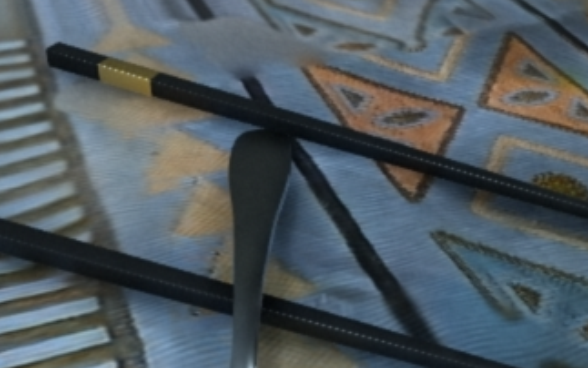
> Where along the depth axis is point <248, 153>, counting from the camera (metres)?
It's roughly 0.222 m from the lens.
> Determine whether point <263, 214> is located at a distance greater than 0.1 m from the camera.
yes
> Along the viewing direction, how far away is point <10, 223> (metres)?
0.196 m, roughly.
